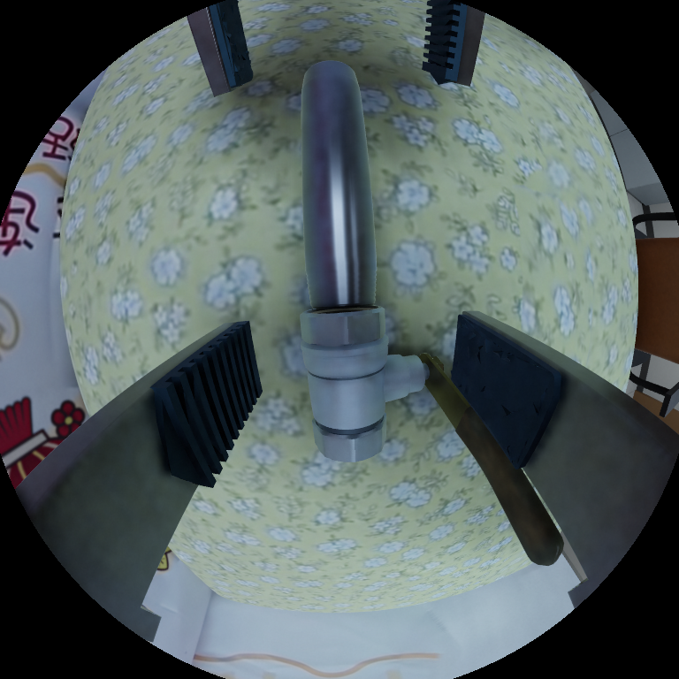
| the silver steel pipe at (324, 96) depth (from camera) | 8 cm |
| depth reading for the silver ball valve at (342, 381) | 10 cm |
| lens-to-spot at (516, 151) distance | 10 cm |
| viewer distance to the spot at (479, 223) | 12 cm |
